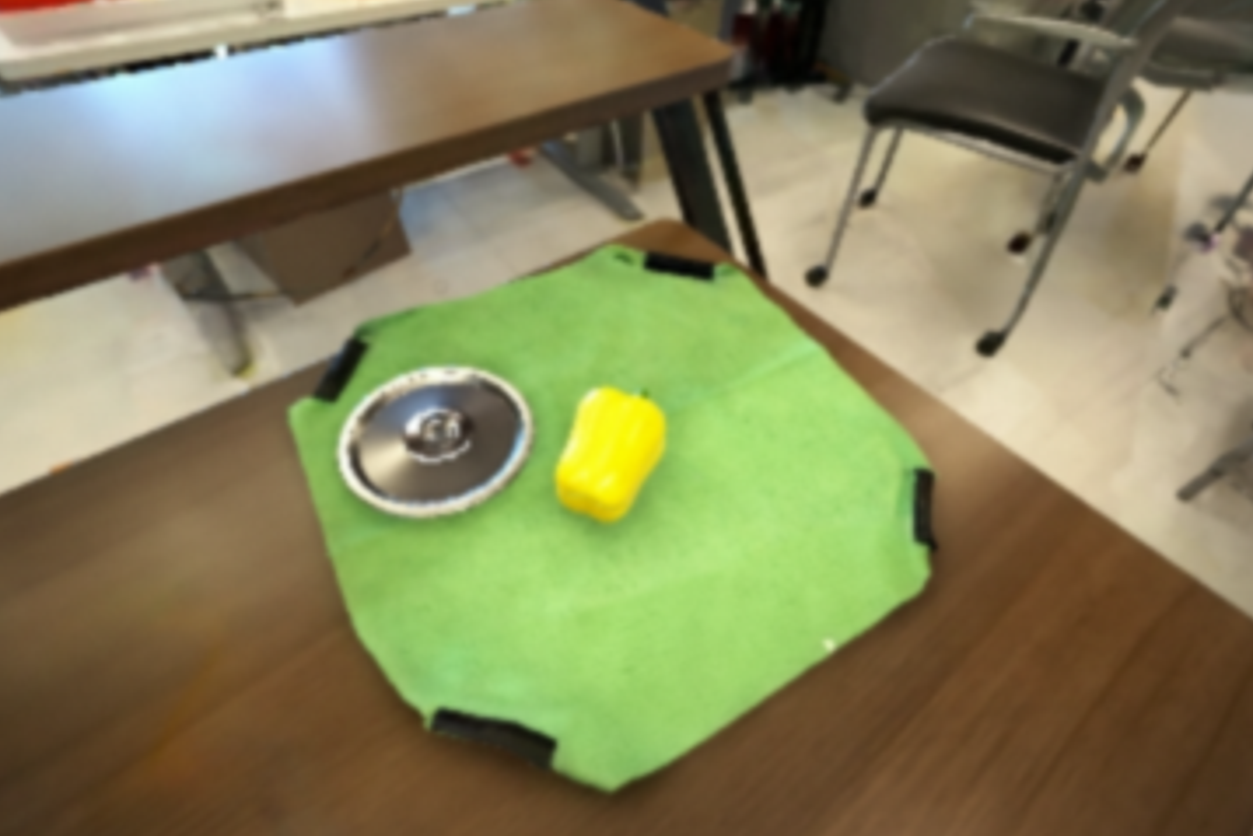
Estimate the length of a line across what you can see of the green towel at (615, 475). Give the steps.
True size ≈ 29.5 cm
Edges: (364, 646), (815, 340)
Size in pixels = √((815 − 364)² + (646 − 340)²) = 545 px
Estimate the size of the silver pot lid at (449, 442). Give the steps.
True size ≈ 9.8 cm
Edges: (340, 442), (535, 442)
Size in pixels = 535 − 340 = 195 px
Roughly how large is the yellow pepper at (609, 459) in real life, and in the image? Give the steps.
True size ≈ 5.9 cm
Edges: (590, 514), (633, 395)
Size in pixels = √((633 − 590)² + (514 − 395)²) = 127 px
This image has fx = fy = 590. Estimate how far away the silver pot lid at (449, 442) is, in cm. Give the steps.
Depth = focal length × true size / size in pixels = 590 × 9.8 / 195 = 29.7 cm
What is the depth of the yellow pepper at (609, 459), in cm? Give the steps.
Depth = focal length × true size / size in pixels = 590 × 5.9 / 127 = 27.4 cm
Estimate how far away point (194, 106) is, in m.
0.27
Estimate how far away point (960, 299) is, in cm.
158.2
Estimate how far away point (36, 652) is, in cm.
24.0
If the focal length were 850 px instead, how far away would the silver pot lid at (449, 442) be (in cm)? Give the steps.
Depth = focal length × true size / size in pixels = 850 × 9.8 / 195 = 42.7 cm
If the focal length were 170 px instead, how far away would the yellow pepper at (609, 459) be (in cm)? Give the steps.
Depth = focal length × true size / size in pixels = 170 × 5.9 / 127 = 7.9 cm
